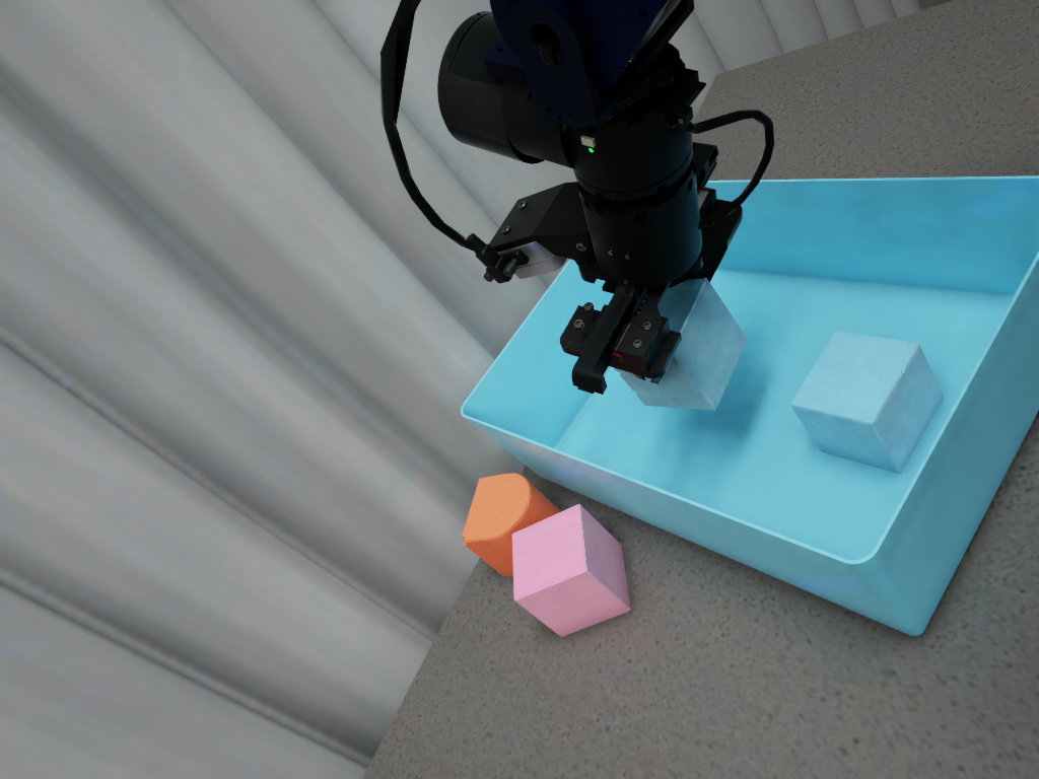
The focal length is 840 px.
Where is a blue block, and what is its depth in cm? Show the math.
Position in the image: (874, 384)
Endpoints: (835, 456), (901, 340)
Apparent span = √((901 − 835)² + (456 − 340)²) = 133 px
Physical span ≈ 8.3 cm
Depth = focal length × physical span ÷ apparent span = 840 × 8.3 ÷ 133 = 52.4 cm
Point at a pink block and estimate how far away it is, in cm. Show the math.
Position in the image: (564, 581)
Endpoints: (547, 518), (588, 626)
Apparent span = √((588 − 547)² + (626 − 518)²) = 116 px
Physical span ≈ 7.8 cm
Depth = focal length × physical span ÷ apparent span = 840 × 7.8 ÷ 116 = 56.5 cm
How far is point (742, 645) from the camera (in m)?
0.495
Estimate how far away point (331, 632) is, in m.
0.600
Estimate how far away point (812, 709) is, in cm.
44.9
